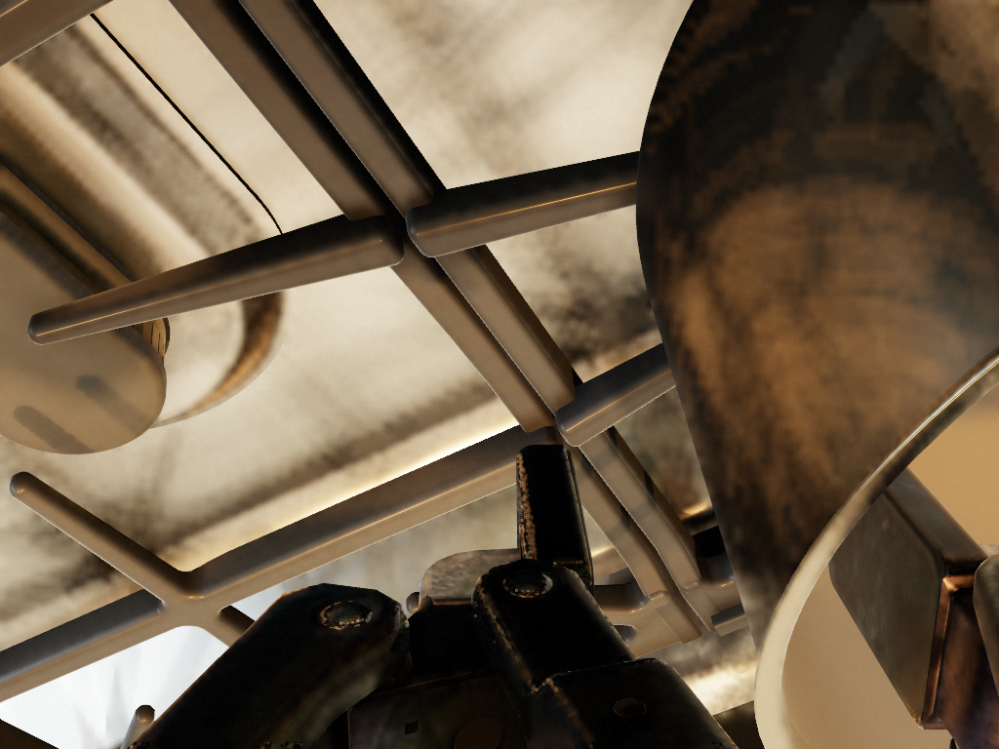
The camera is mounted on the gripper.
1. Would the gripper still be short of the point at <339, 437> after advancing 40 centimeters in the direction it points?
No.
2. remaining end effector advance to the point at <591, 373>?
20.2 centimeters.
3. Along the tool's pointing axis, how far past the tip is the point at <517, 129>?
15.8 centimeters.
4. How far left or right should I steer the arm to line up with the point at <339, 437>?
Left by 7.3 centimeters.
